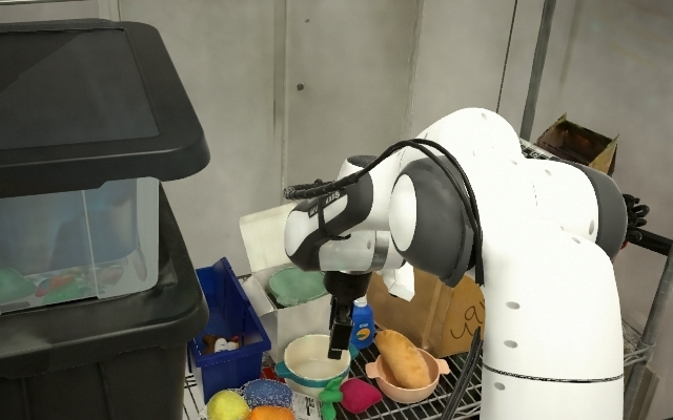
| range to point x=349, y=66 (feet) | 7.4 |
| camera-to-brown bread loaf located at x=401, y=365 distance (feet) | 4.5 |
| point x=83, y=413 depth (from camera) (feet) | 3.9 |
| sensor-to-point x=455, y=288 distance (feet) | 4.6 |
